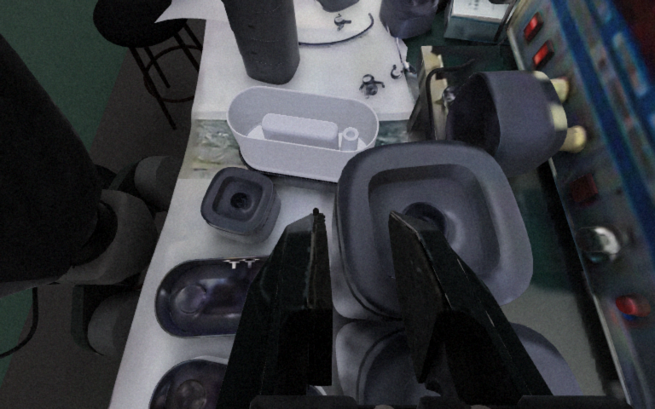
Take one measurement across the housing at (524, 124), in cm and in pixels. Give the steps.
Actual size ≈ 9.3 cm
Endpoints: (462, 85), (560, 147)
Size in pixels = sqrt((560 - 462)^2 + (147 - 85)^2) = 116 px
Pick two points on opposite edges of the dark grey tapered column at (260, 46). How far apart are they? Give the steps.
Actual size ≈ 8.7 cm
Endpoints: (240, 53), (297, 35)
Size in pixels = sqrt((297 - 240)^2 + (53 - 35)^2) = 60 px
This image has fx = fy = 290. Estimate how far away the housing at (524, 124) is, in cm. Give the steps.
Distance from the camera = focal length * actual size / size in pixels = 290 * 9.3 / 116 = 23.2 cm
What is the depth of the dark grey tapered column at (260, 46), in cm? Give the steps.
Distance from the camera = focal length * actual size / size in pixels = 290 * 8.7 / 60 = 42.0 cm
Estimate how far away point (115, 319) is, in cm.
39.7
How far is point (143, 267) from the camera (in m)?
0.458
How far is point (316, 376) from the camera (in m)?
0.067
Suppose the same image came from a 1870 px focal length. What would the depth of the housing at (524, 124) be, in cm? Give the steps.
Distance from the camera = focal length * actual size / size in pixels = 1870 * 9.3 / 116 = 149.9 cm
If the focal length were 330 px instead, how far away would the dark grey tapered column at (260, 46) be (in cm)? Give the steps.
Distance from the camera = focal length * actual size / size in pixels = 330 * 8.7 / 60 = 47.8 cm
